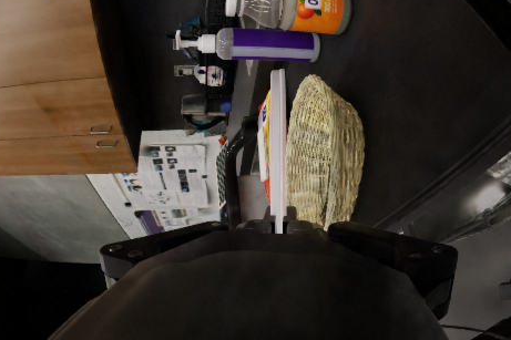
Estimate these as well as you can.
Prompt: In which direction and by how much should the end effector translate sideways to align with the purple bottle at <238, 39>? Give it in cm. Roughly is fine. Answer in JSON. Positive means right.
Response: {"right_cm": -7}

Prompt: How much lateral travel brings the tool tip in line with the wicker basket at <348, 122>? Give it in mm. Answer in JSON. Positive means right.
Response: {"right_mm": 65}

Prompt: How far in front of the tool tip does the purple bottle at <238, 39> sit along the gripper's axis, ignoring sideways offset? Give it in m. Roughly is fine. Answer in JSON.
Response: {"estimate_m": 0.22}

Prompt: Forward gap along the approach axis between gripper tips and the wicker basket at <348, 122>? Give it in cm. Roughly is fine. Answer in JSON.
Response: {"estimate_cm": 12}

